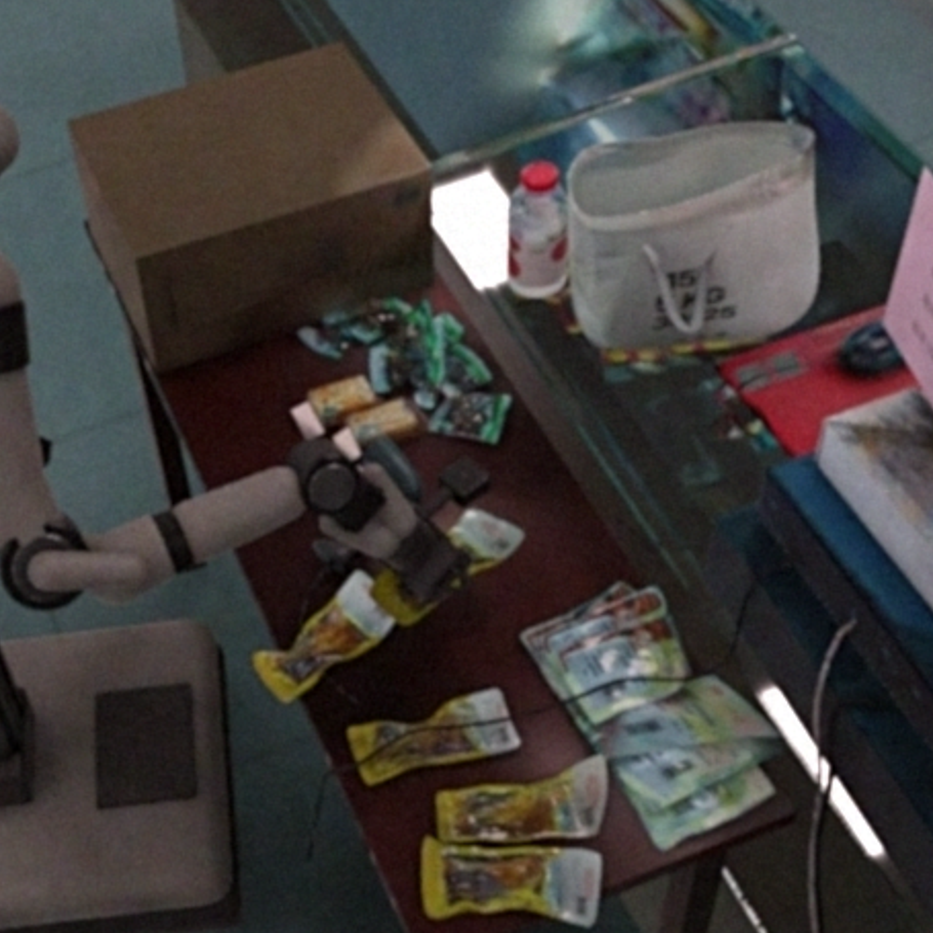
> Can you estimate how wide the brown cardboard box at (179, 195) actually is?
~0.46 meters
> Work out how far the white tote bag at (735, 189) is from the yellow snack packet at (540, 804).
~0.69 meters
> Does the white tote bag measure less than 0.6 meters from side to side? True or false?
true
